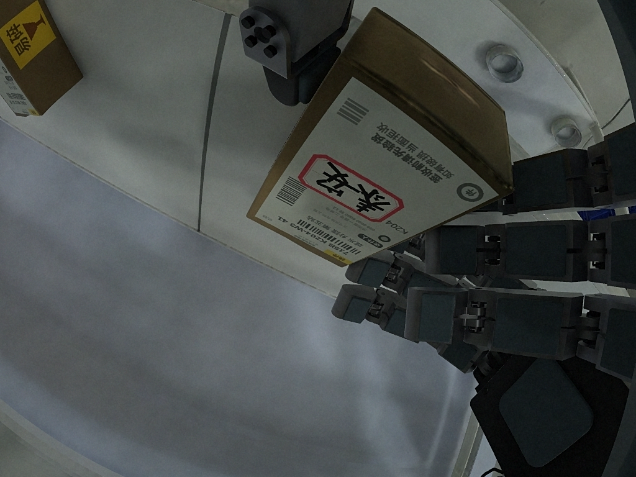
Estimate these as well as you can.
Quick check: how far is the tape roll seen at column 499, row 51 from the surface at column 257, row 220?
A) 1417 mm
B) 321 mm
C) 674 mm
C)
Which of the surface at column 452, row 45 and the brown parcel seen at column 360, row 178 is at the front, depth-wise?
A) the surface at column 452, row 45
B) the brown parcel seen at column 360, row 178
B)
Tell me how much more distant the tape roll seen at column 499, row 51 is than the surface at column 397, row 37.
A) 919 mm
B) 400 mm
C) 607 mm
B)
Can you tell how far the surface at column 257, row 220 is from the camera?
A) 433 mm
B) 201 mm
B)
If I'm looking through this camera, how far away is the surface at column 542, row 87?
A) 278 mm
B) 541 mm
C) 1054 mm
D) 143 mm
B)
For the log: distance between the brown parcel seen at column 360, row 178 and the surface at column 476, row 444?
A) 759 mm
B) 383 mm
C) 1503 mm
A)
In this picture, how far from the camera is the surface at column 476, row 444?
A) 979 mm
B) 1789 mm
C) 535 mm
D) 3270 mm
C)
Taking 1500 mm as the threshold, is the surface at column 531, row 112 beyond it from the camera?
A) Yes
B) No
B)
